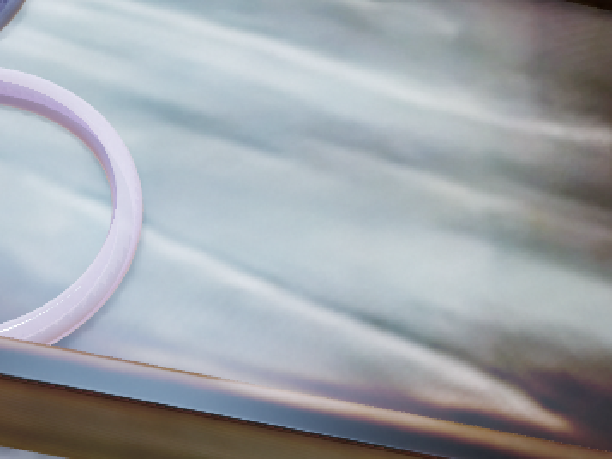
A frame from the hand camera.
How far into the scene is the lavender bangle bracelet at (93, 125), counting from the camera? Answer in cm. The depth is 19.8 cm.
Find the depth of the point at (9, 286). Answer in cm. I'd say 18.4 cm.
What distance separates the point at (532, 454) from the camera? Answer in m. That's 0.153 m.
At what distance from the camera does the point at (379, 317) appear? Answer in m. I'd estimate 0.192 m.
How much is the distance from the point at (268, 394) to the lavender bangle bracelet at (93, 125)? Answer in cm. I get 7.5 cm.
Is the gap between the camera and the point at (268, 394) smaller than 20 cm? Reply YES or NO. YES
